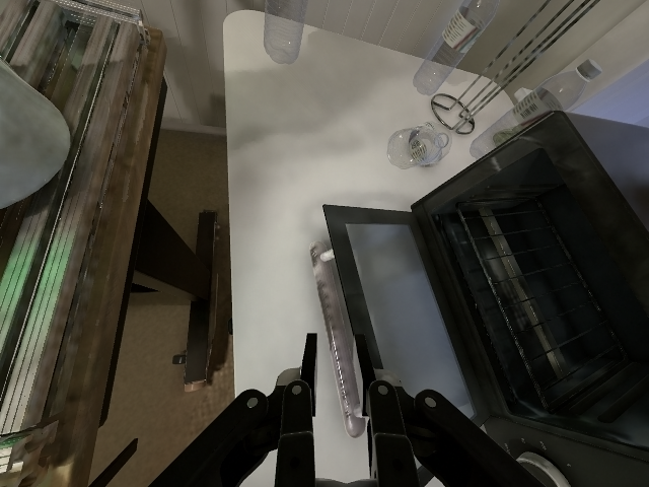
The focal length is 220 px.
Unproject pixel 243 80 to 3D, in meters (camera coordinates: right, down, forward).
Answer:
(-0.135, -0.273, 0.367)

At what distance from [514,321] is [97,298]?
50.6 centimetres

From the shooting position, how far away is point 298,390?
0.10m

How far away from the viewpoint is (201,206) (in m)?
1.02

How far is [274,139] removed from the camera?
0.34 metres

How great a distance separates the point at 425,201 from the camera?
1.056 ft

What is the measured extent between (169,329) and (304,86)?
0.92 meters

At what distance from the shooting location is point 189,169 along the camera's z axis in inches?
41.74

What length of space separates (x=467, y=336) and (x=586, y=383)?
5.55 inches

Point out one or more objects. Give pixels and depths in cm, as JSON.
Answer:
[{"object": "water bottle", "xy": [475, 19], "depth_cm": 38.9}, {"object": "empty bottle", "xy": [430, 143], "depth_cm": 32.3}]

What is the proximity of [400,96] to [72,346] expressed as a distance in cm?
64.3

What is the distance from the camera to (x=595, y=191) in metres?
0.18

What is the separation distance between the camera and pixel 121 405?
0.72 metres

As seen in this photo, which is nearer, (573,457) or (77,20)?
(573,457)

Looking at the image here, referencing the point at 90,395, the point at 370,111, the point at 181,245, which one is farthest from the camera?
the point at 181,245

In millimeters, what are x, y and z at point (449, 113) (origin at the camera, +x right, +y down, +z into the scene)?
(304, -316, 530)

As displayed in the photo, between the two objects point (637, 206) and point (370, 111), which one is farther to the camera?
point (370, 111)

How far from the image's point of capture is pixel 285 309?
261mm
